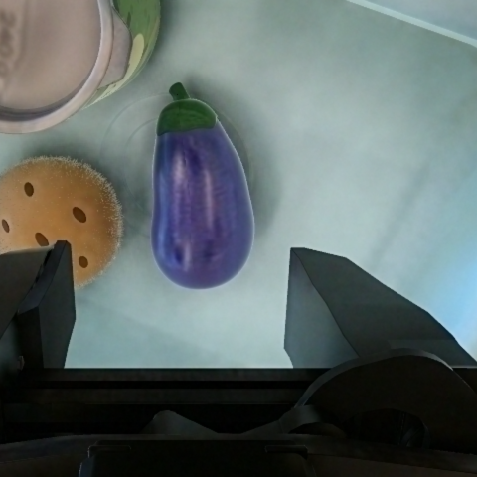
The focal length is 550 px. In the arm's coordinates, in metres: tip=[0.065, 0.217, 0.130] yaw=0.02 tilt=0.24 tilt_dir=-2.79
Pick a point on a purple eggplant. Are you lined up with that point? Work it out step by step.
Purple eggplant: at (200, 214)
Going straight down, the gripper lands at: (215, 206)
Error right in the picture ~ -0.005 m
Error up in the picture ~ -0.002 m
Picture right, in the arm's axes = (cos(yaw), sin(yaw)) = (cos(0.02), sin(0.02)) = (1.000, 0.020)
Picture up, in the arm's axes = (-sin(yaw), cos(yaw)) = (-0.020, 1.000)
Move = error right * picture right + error up * picture up = -0.005 * (1.000, 0.020) + (-0.002) * (-0.020, 1.000) = (-0.005, -0.002) m
Goal = tip + move = (0.065, 0.217) + (-0.005, -0.002) = (0.060, 0.215) m
Distance to move = sqrt((-0.005)**2 + (-0.002)**2) = 0.005 m
Lined up (within 0.02 m)? 0.005 < 0.02, so yes
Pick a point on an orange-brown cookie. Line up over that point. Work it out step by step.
Orange-brown cookie: at (84, 217)
Going straight down, the gripper lands at: (215, 206)
Error right in the picture ~ -0.050 m
Error up in the picture ~ -0.011 m
Picture right, in the arm's axes = (cos(yaw), sin(yaw)) = (cos(0.02), sin(0.02)) = (1.000, 0.020)
Picture up, in the arm's axes = (-sin(yaw), cos(yaw)) = (-0.020, 1.000)
Move = error right * picture right + error up * picture up = -0.050 * (1.000, 0.020) + (-0.011) * (-0.020, 1.000) = (-0.050, -0.012) m
Goal = tip + move = (0.065, 0.217) + (-0.050, -0.012) = (0.015, 0.205) m
Distance to move = sqrt((-0.050)**2 + (-0.012)**2) = 0.051 m
Already lined up (within 0.02 m)? 0.051 >= 0.02, so no
